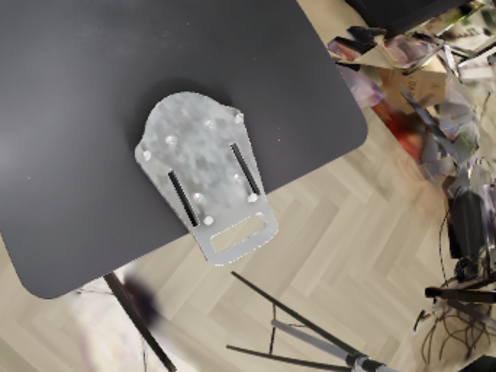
Question: Looking at the metal plate at pixel (205, 157), how wide is it? A rough figure will do. Tell me briefly.
Answer: Something like 16 cm.

Question: Need to know how long the metal plate at pixel (205, 157) is before moving on. A rough figure will do. Tell me briefly.
Answer: Around 28 cm long.

